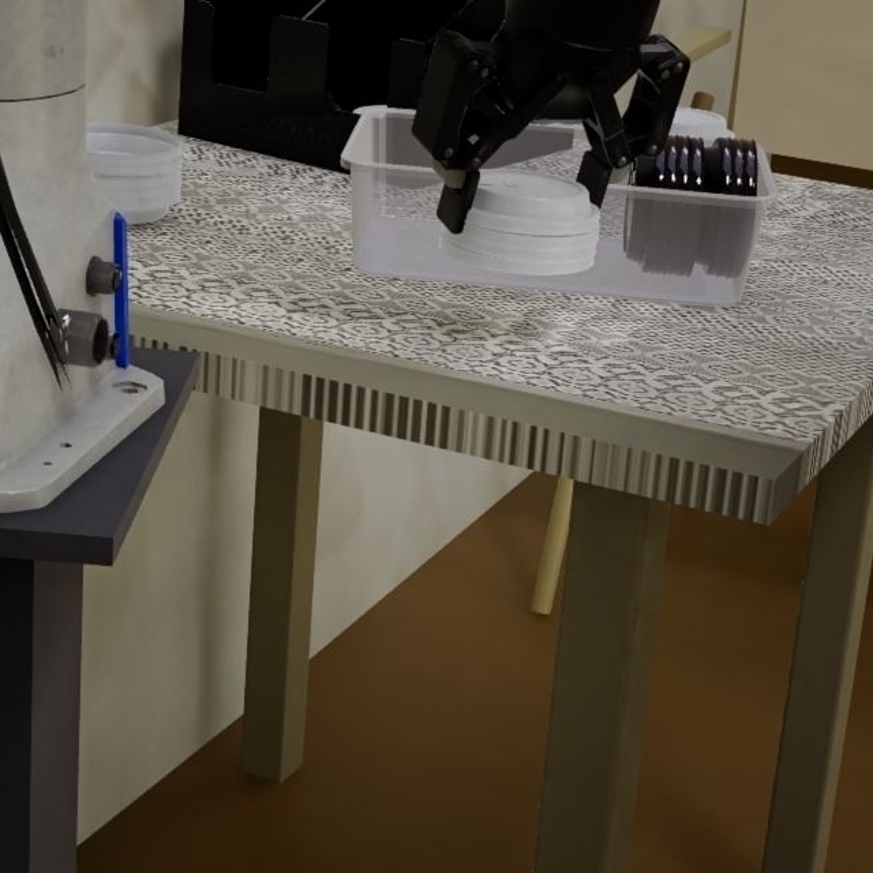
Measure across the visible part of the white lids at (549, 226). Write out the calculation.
Actual size ≈ 7.2 cm
Opposite edges: (466, 214), (598, 233)
Size in the image = sqrt((598 - 466)^2 + (233 - 214)^2) = 133 px
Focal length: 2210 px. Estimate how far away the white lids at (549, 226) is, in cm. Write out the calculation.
Distance from the camera = focal length * actual size / size in the image = 2210 * 7.2 / 133 = 119.6 cm
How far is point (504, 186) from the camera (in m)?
1.152
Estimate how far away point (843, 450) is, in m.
1.544
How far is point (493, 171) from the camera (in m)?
1.182
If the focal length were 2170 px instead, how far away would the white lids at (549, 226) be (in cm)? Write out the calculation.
Distance from the camera = focal length * actual size / size in the image = 2170 * 7.2 / 133 = 117.5 cm
